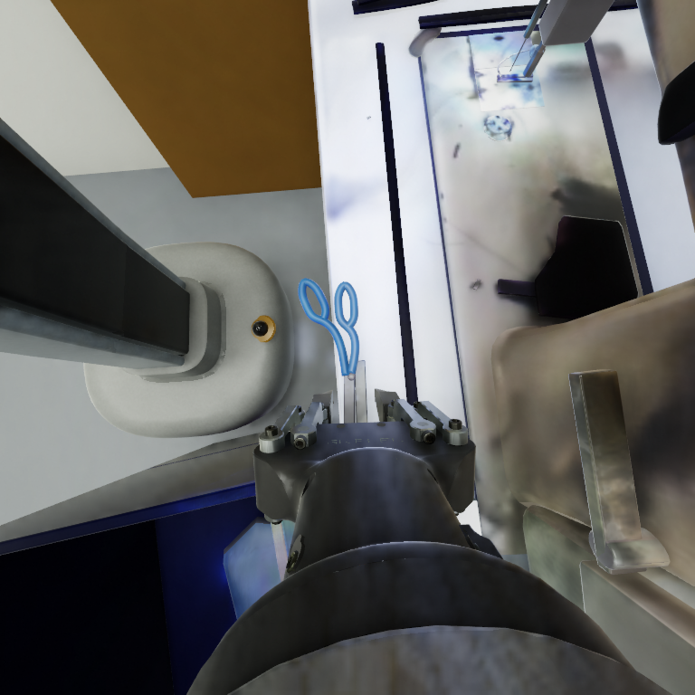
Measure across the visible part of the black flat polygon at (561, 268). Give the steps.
Real size ~ 12.8 cm
Opposite edges: (497, 285), (628, 252)
Apparent size = sqrt((628 - 497)**2 + (285 - 252)**2) = 135 px
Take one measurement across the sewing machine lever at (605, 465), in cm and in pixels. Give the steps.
Real size ~ 9.1 cm
Opposite edges: (579, 372), (635, 572)
Apparent size = sqrt((635 - 579)**2 + (572 - 372)**2) = 208 px
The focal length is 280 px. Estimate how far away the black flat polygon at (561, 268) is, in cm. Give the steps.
Distance = focal length * real size / apparent size = 280 * 12.8 / 135 = 26.5 cm
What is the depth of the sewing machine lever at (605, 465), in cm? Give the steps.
Distance = focal length * real size / apparent size = 280 * 9.1 / 208 = 12.2 cm
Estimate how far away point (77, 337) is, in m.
0.353
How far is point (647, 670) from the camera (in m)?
0.113
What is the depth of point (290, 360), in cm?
84.6
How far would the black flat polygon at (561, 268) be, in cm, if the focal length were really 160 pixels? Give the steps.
Distance = focal length * real size / apparent size = 160 * 12.8 / 135 = 15.2 cm
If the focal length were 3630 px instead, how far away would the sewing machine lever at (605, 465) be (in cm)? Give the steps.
Distance = focal length * real size / apparent size = 3630 * 9.1 / 208 = 158.8 cm
